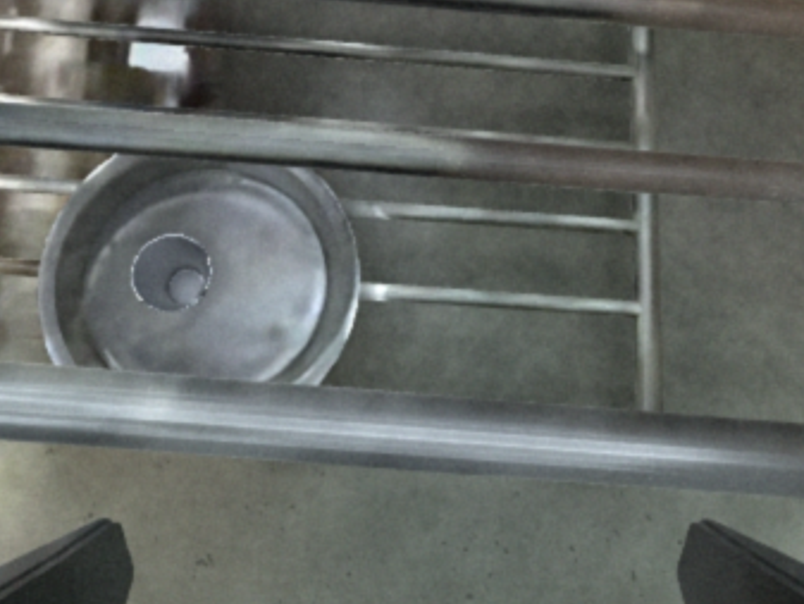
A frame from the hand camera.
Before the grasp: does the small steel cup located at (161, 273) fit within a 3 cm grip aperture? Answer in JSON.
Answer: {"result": false}
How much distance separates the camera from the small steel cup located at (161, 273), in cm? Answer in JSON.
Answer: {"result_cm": 74.4}
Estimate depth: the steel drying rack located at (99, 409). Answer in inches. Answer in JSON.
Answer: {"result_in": 11.5}
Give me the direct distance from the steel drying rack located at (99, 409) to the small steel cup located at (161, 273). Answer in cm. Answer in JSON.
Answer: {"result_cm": 46.3}
